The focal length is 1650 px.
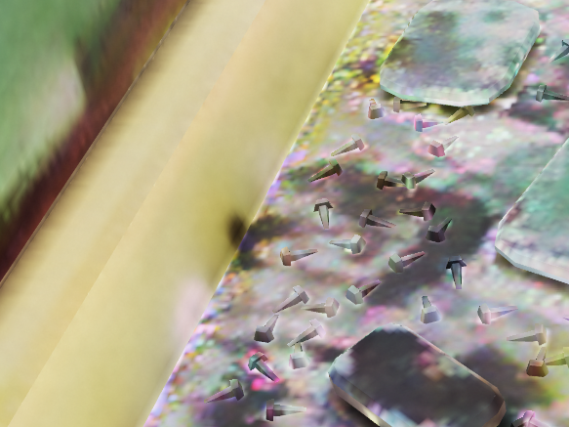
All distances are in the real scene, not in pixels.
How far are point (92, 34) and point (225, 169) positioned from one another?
0.027 m

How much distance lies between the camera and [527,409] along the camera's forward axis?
0.678ft

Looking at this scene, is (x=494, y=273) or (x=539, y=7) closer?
(x=494, y=273)

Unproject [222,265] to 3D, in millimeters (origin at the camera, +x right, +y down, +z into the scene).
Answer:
(-9, 7, 237)

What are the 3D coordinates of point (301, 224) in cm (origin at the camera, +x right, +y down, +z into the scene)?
(0.2, 0.2, 24.2)

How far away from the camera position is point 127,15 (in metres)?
0.249

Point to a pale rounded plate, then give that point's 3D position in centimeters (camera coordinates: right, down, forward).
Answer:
[438,46], at (2.5, -2.7, 26.2)

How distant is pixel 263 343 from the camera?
0.225 m

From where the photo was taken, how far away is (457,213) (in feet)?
0.778

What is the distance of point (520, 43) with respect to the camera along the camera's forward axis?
0.849 feet

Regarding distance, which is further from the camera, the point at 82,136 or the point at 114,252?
the point at 82,136

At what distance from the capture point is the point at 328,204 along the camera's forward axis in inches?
9.55

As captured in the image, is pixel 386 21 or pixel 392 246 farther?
pixel 386 21

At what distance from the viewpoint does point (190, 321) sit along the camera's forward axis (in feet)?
0.751

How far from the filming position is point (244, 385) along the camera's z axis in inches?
8.64

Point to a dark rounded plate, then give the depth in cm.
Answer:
(423, 400), 20.4 cm

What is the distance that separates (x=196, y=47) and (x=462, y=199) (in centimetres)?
4.5
